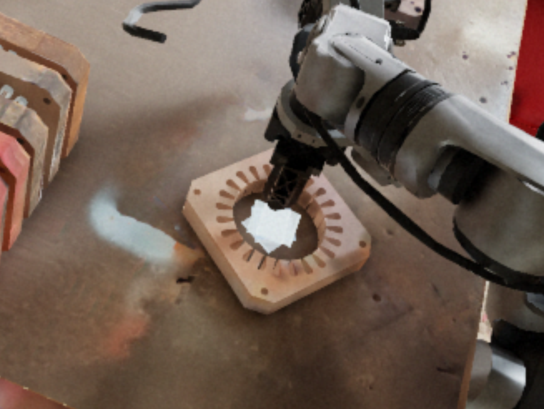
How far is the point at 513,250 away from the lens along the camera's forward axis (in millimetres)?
536

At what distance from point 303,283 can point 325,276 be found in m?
0.021

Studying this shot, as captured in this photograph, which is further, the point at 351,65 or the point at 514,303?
the point at 514,303

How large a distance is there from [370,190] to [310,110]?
2.63 inches

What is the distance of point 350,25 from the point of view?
0.617 meters

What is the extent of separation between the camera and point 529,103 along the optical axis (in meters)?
1.632

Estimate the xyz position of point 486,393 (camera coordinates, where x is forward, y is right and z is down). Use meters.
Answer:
(0.976, 0.212, 0.188)

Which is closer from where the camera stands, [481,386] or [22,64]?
[22,64]

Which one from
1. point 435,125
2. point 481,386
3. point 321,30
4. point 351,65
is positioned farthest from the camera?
point 481,386

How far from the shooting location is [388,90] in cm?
56.3

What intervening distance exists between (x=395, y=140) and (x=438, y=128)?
2.9cm

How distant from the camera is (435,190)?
56.8 cm

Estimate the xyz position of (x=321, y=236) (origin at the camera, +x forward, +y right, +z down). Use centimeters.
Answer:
(80.8, 4.2, 2.7)

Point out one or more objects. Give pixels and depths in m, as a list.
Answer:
- empty stator core (351, 253): 0.793 m

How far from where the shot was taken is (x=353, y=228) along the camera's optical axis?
2.652 feet

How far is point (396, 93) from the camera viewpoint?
22.09 inches

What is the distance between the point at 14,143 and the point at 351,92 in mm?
243

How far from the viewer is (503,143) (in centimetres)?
53.3
